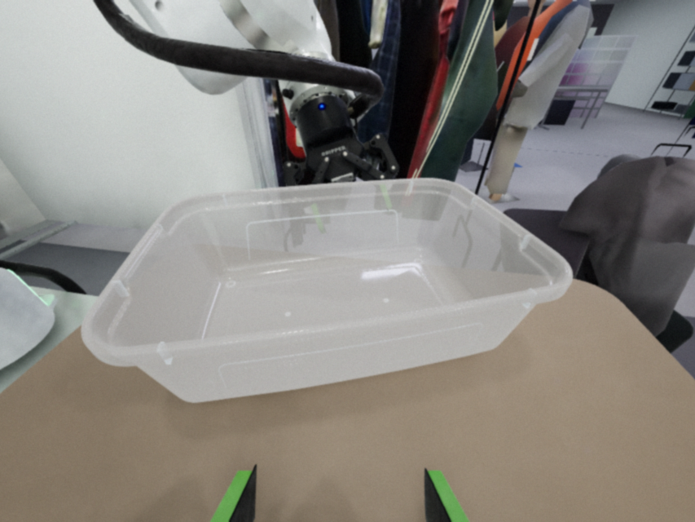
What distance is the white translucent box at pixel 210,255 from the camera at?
Roughly 31.5cm from the viewpoint.
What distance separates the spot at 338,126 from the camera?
Approximately 33.4cm.
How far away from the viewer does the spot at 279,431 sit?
20.1cm.
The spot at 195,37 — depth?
Looks like 29.4cm.
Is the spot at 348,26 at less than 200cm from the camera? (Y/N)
Y.
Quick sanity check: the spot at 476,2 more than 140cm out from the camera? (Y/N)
N.
